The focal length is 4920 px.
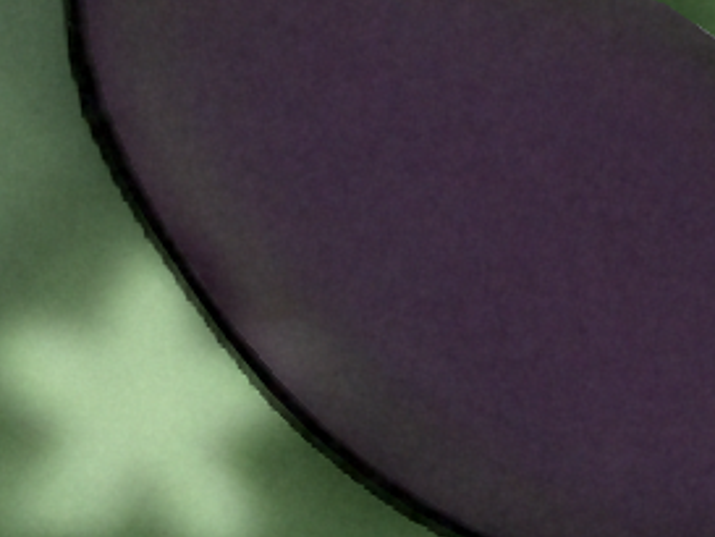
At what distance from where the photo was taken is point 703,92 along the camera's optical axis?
0.372 m

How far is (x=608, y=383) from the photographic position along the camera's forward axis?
0.365 metres

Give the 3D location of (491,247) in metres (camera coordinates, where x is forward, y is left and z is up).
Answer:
(0.363, -0.010, 0.002)

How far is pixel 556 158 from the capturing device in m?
0.366

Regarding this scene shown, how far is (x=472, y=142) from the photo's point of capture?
0.365 meters

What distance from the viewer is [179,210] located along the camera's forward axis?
359mm

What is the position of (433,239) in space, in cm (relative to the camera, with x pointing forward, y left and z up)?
(36.2, -0.6, 0.2)

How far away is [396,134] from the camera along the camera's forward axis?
0.364 meters

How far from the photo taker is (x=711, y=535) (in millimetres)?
366

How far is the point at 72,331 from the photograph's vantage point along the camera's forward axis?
0.357m

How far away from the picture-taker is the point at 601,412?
1.195 feet

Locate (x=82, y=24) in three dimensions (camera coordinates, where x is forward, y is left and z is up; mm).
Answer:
(360, 20, 18)
